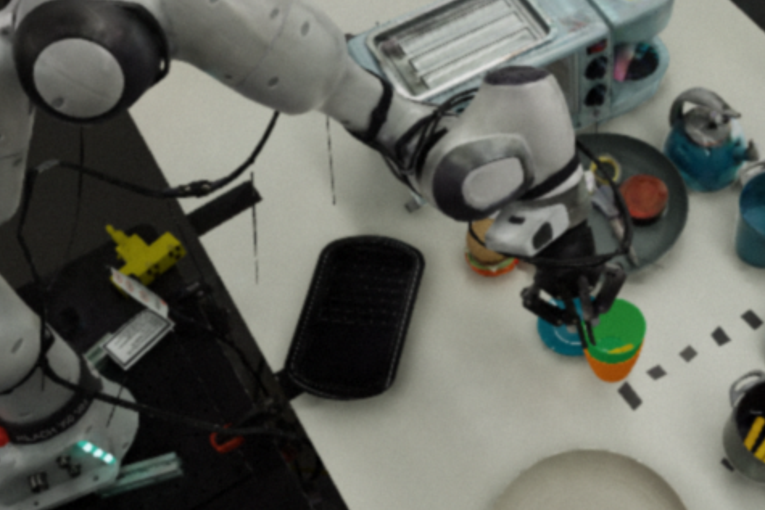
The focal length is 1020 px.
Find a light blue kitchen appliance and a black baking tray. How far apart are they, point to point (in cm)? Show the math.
Light blue kitchen appliance: pixel (488, 32), depth ~ 138.8 cm
Black baking tray: pixel (371, 337), depth ~ 140.4 cm
Offset across the image ~ 44.3 cm
Depth offset = 140.4 - 138.8 = 1.6 cm
Distance = sqrt(offset across the image**2 + depth offset**2) = sqrt(44.3**2 + 1.6**2) = 44.3 cm
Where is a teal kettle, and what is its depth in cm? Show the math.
Location: (714, 166)
Edge pixels: (676, 96), (734, 181)
Size in pixels = sqrt((734 - 676)**2 + (181 - 96)**2) = 103 px
Actual size ~ 14.6 cm
Distance from the camera = focal length * actual size / size in pixels = 1020 * 14.6 / 103 = 144.6 cm
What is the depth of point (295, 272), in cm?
147.3
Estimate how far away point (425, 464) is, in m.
1.31
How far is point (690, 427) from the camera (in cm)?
129.2
